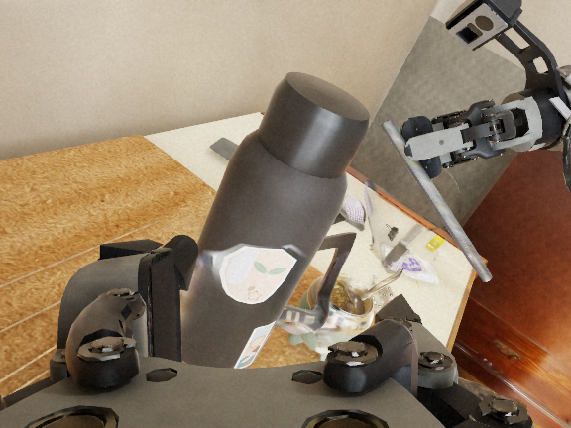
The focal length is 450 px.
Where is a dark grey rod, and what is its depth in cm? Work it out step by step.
Pixel: (396, 139)
Edge pixels: (385, 121), (488, 281)
Span in the image = √((488 - 385)² + (281 - 121)²) = 190 px
Real span ≈ 17.6 cm
Distance from the camera = focal length · real span / span in the image = 450 · 17.6 / 190 = 41.7 cm
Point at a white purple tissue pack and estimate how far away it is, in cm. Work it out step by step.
Pixel: (420, 271)
Edge pixels: (397, 260), (438, 276)
Span in the image = √((438 - 397)² + (276 - 260)²) = 44 px
Real span ≈ 8.1 cm
Distance from the camera = focal length · real span / span in the image = 450 · 8.1 / 44 = 82.8 cm
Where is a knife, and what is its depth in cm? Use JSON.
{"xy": [399, 253], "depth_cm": 79.6}
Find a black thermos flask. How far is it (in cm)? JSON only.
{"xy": [291, 211], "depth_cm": 31.8}
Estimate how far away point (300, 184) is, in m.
0.314
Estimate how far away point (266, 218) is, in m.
0.321
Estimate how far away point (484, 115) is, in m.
0.394
